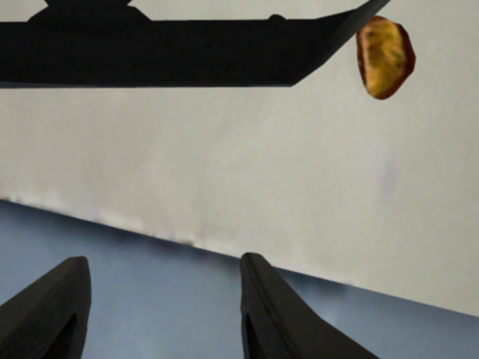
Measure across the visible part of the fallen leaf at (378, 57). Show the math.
Real size ≈ 2.4 cm
Edges: (358, 64), (411, 46)
Apparent size = √((411 − 358)² + (64 − 46)²) = 56 px
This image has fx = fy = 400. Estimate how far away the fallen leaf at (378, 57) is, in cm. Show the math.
Distance from the camera = focal length × real size / apparent size = 400 × 2.4 / 56 = 17.1 cm
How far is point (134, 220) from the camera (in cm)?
16.1
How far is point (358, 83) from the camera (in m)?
0.168
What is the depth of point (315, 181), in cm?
16.1
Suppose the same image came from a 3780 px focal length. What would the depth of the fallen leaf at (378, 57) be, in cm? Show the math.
Distance from the camera = focal length × real size / apparent size = 3780 × 2.4 / 56 = 162.0 cm
